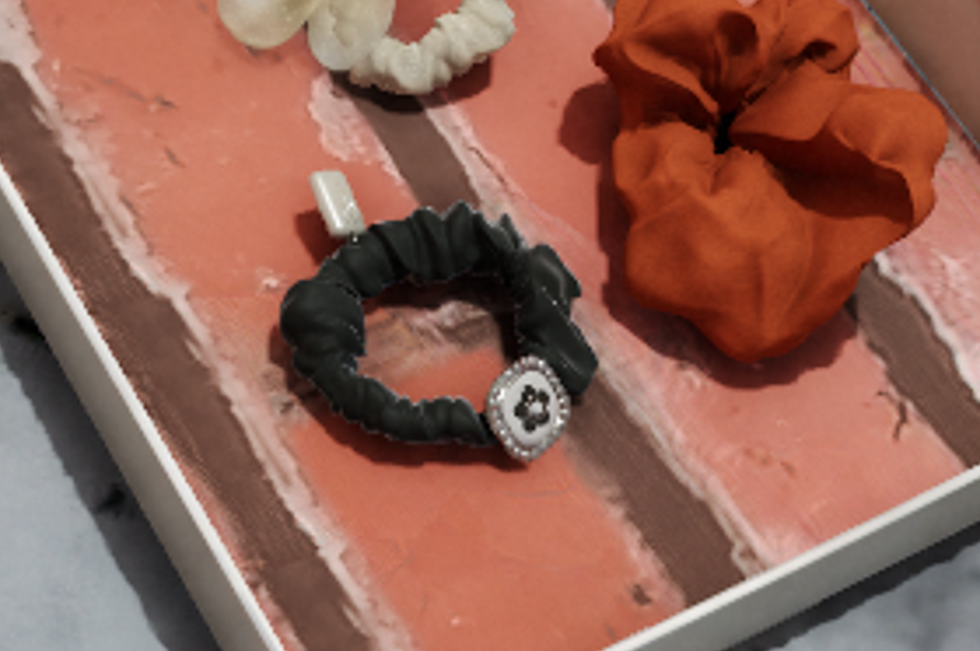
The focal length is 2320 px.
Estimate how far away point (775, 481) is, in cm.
52.2
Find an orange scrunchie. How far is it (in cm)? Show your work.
Location: (764, 236)
Endpoints: (612, 29), (861, 269)
Size in the image = sqrt((861 - 612)^2 + (269 - 29)^2) = 346 px
Real size ≈ 8.1 cm
Distance from the camera = focal length * real size / size in the image = 2320 * 8.1 / 346 = 54.3 cm
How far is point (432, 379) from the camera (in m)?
0.520
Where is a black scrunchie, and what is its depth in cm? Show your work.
Location: (537, 421)
Endpoints: (287, 288), (598, 359)
Size in the image = sqrt((598 - 287)^2 + (359 - 288)^2) = 319 px
Real size ≈ 7.3 cm
Distance from the camera = focal length * real size / size in the image = 2320 * 7.3 / 319 = 53.1 cm
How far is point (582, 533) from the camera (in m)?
0.505
